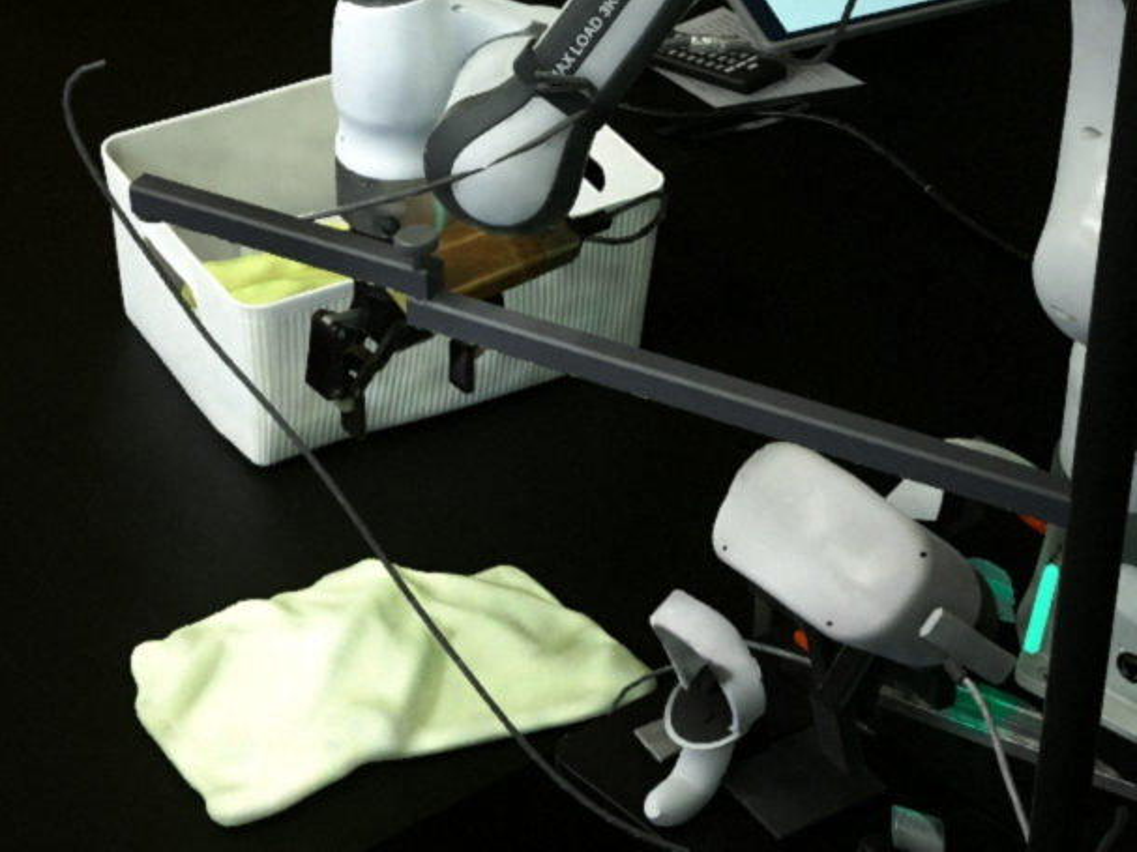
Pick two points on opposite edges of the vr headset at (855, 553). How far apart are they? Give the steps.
True size ≈ 20.4 cm
Opposite edges: (765, 445), (962, 680)
Apparent size = √((962 - 765)² + (680 - 445)²) = 307 px
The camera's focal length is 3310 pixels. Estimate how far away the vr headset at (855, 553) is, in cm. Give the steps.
Distance = focal length · true size / apparent size = 3310 · 20.4 / 307 = 219.9 cm
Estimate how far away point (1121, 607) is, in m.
2.131
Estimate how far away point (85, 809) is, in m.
2.305
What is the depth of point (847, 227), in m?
2.882
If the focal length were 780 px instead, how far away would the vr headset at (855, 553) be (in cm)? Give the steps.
Distance = focal length · true size / apparent size = 780 · 20.4 / 307 = 51.8 cm
